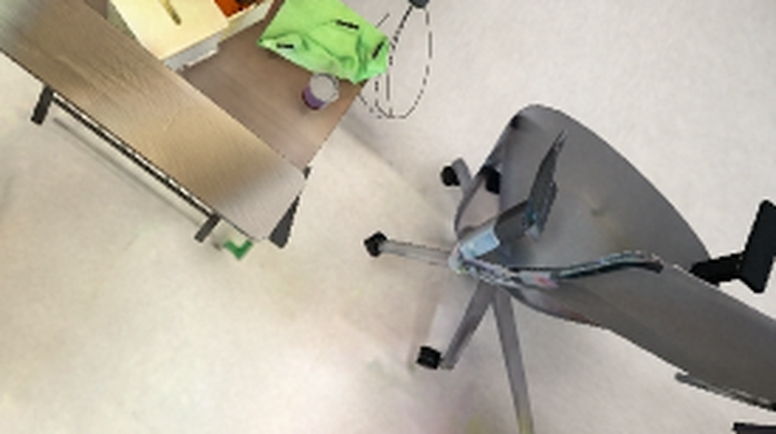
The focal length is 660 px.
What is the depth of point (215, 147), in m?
1.07
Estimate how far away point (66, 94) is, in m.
1.01
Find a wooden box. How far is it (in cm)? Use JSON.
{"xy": [139, 4], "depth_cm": 110.1}
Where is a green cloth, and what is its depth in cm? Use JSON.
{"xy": [351, 40], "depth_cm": 133.8}
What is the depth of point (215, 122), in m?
1.08
